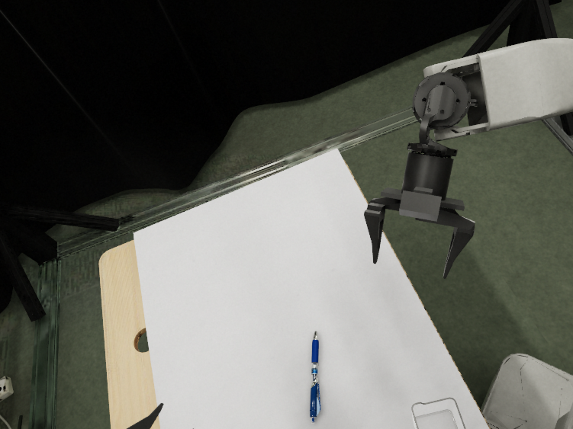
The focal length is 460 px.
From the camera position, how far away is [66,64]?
1403 millimetres

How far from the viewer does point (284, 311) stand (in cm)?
84.2

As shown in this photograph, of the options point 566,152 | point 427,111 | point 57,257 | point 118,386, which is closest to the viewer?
point 427,111

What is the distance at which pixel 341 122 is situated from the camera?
1962mm

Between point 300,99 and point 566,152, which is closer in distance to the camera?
point 566,152

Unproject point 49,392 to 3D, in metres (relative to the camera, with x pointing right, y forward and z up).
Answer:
(-0.802, 1.578, -0.604)

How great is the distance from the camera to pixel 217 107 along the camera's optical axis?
1.932 m

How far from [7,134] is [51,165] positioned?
0.636 ft

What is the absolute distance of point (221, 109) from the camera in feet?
6.427

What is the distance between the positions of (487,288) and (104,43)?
1.387m

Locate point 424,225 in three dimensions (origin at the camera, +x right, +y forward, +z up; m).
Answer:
(0.487, 1.595, -0.040)

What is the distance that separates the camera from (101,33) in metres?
1.356

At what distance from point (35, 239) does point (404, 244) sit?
140.2 cm

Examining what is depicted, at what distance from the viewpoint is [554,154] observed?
1.624 meters

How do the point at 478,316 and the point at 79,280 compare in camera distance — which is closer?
the point at 478,316

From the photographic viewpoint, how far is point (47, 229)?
1959 millimetres

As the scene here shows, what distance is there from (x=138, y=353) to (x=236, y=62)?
52.05 inches
